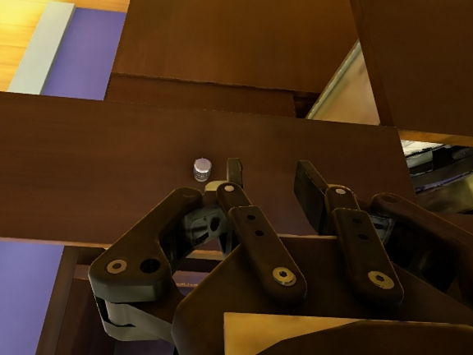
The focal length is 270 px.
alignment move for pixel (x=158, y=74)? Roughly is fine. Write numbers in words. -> Fifteen centimetres left, two centimetres up.
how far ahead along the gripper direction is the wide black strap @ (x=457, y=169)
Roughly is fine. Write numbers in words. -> Twenty-two centimetres.
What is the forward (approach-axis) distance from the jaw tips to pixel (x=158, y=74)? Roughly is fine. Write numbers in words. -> Thirty-nine centimetres.
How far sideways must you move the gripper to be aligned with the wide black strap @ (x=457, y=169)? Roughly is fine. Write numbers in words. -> Thirty-three centimetres right.
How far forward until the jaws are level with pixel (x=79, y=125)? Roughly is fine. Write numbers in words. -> Six centimetres.
